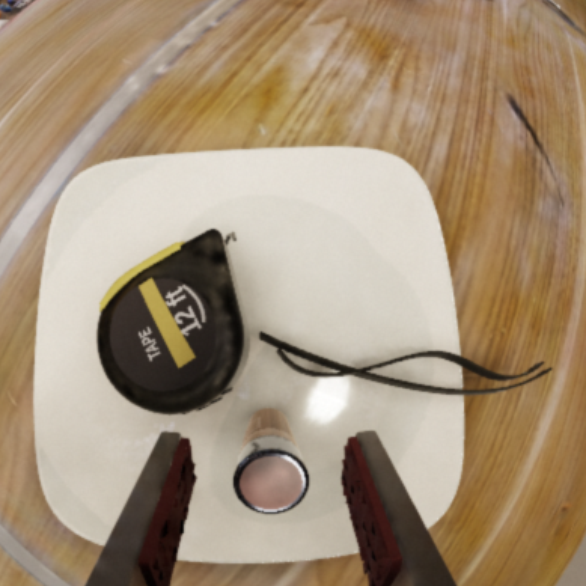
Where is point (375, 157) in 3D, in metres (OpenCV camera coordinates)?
(0.044, -0.069, 0.165)

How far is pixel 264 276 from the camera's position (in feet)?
0.547

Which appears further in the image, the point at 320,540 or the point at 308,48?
the point at 308,48

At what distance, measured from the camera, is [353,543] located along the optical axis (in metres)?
0.134

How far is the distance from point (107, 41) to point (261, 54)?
0.459 ft

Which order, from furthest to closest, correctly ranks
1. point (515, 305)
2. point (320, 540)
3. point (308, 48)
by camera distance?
point (308, 48) → point (515, 305) → point (320, 540)

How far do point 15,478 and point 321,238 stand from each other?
23.0 cm

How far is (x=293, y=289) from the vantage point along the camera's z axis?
0.167m

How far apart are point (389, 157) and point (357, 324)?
86 mm

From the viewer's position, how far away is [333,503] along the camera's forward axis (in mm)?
144

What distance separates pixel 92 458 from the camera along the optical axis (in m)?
0.137

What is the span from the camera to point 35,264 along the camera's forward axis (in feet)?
0.542

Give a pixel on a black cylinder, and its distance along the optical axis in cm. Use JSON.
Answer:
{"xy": [276, 461], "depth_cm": 7.9}

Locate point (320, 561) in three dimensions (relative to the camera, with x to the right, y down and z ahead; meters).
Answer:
(0.018, 0.147, 0.149)

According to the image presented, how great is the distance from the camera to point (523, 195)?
0.200 m

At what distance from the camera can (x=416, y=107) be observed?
206 millimetres

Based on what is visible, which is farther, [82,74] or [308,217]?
[82,74]

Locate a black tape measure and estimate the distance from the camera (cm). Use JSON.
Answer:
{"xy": [173, 360], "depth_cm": 12.0}

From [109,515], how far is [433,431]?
15.8 centimetres
